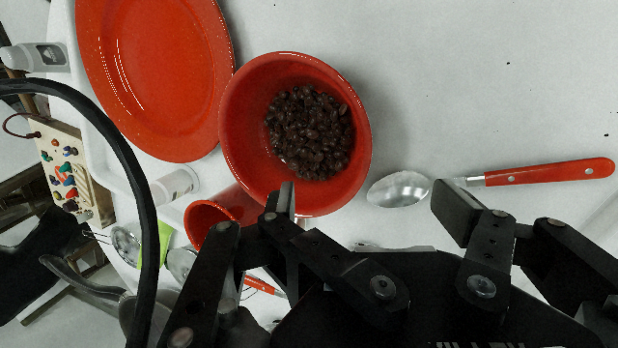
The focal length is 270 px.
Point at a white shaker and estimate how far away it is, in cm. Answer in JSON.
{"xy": [51, 59], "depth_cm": 40.0}
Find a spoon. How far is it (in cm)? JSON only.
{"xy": [576, 166], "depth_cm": 21.4}
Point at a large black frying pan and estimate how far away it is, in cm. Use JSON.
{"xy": [130, 300], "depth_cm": 58.4}
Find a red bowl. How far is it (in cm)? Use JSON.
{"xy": [254, 162], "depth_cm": 31.3}
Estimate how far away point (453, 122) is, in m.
0.244
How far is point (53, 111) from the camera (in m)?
0.500
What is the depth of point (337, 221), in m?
0.335
